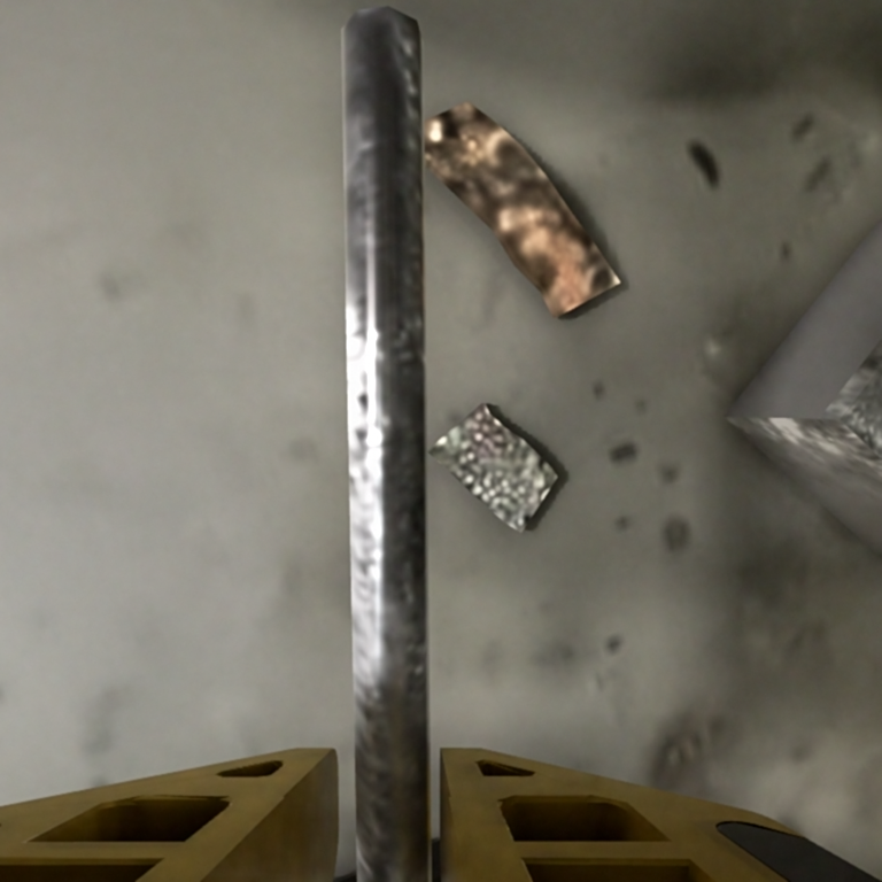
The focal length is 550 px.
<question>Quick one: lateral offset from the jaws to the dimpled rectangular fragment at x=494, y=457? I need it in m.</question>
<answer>0.020 meters to the right.</answer>
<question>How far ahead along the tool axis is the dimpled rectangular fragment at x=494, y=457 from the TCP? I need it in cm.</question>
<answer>Approx. 7.3 centimeters.</answer>
